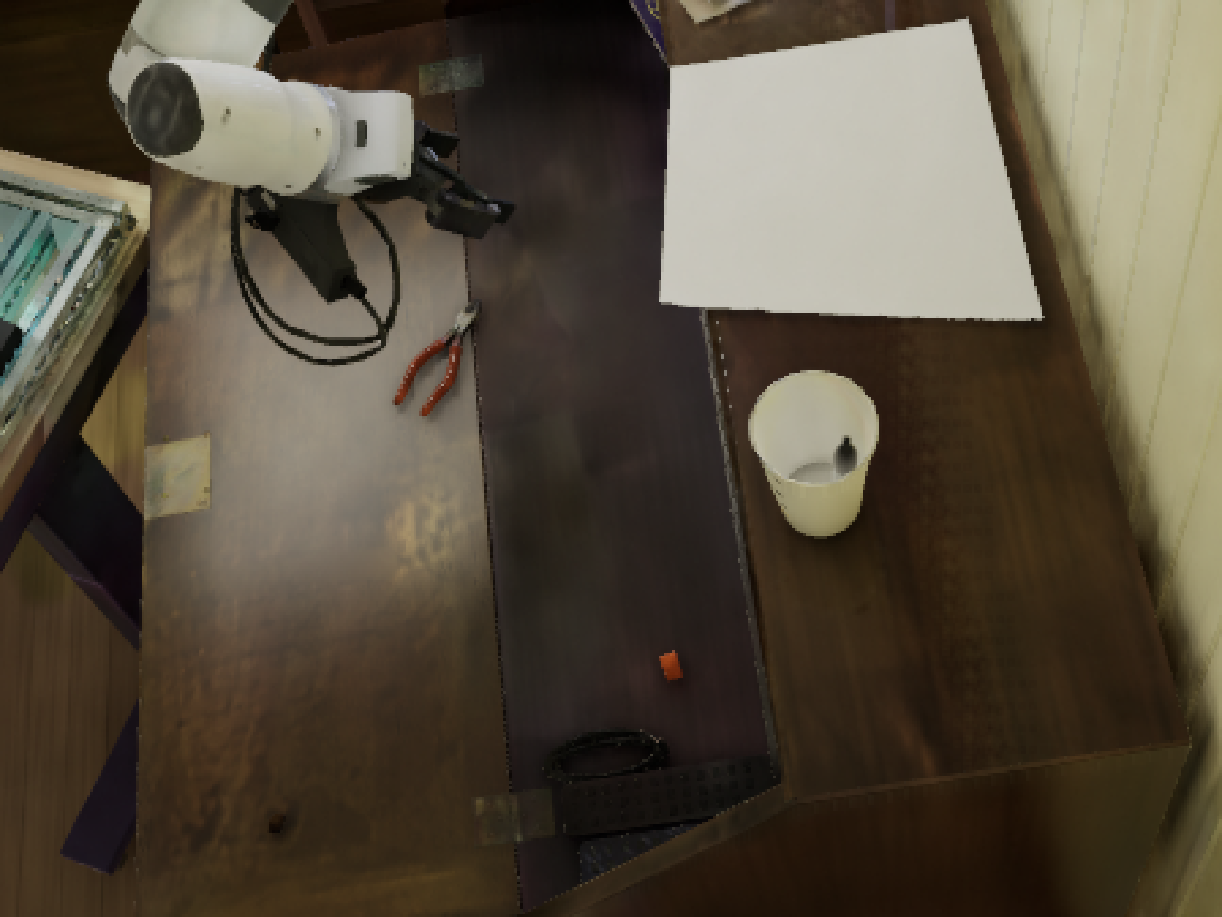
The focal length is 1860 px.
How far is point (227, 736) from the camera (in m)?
1.64
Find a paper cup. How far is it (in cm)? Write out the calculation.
Pixel: (796, 414)
Edge pixels: (768, 474), (878, 424)
Apparent span = sqrt((878 - 768)^2 + (474 - 424)^2) = 121 px
True span: about 8.7 cm
Depth = focal length * true span / apparent span = 1860 * 8.7 / 121 = 133.7 cm
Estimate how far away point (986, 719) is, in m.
1.27
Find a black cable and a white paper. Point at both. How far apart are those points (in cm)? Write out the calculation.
Black cable: at (627, 738), depth: about 155.3 cm
White paper: at (839, 151), depth: about 151.2 cm
Difference in the image plane: about 51.4 cm
Depth difference = 155.3 - 151.2 = 4.1 cm
Straight-line distance = sqrt(difference in the image plane^2 + depth difference^2) = sqrt(51.4^2 + 4.1^2) = 51.6 cm
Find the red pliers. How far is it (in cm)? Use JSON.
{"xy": [442, 344], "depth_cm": 177.9}
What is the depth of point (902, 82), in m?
1.54
